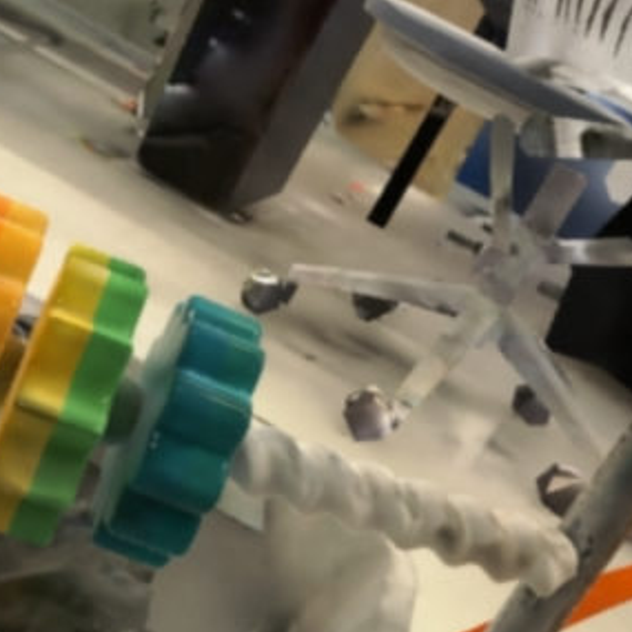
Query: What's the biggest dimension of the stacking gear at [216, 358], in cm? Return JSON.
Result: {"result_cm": 9.9}
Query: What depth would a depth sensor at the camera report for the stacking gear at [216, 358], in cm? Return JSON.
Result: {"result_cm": 38.2}
